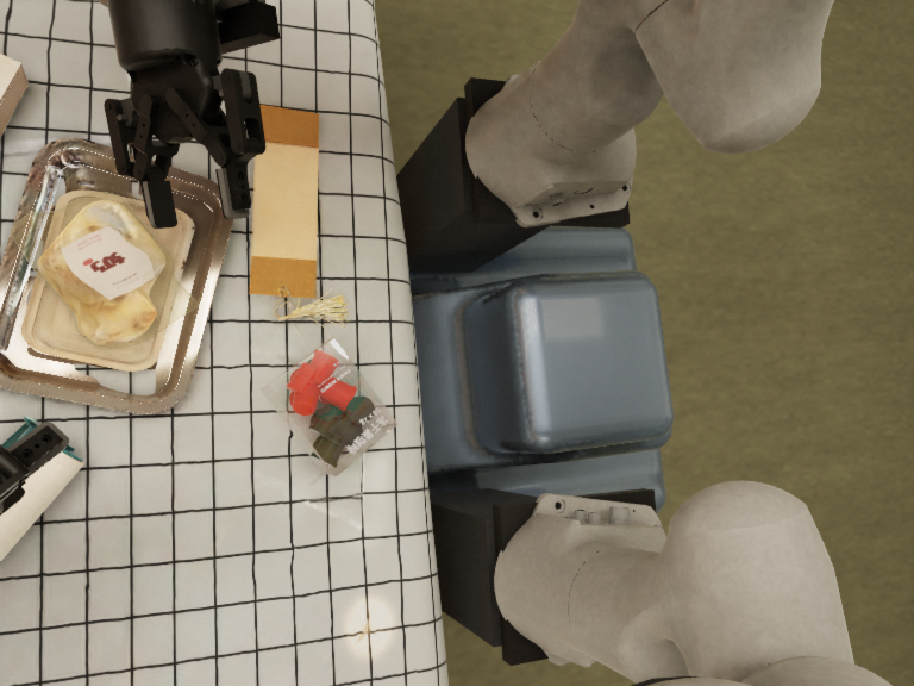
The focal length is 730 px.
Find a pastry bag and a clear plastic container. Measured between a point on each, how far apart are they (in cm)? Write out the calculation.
Pastry bag: pixel (99, 255), depth ≈ 66.4 cm
Clear plastic container: pixel (351, 413), depth ≈ 70.8 cm
Difference in the image plane ≈ 27.0 cm
Depth difference = 70.8 − 66.4 = 4.4 cm
Total distance = √(difference in the image plane² + depth difference²) = √(27.0² + 4.4²) = 27.4 cm
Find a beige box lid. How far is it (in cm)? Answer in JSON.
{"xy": [55, 323], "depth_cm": 69.0}
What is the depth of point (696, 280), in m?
1.861
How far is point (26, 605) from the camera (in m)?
0.662
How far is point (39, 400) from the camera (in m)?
0.685
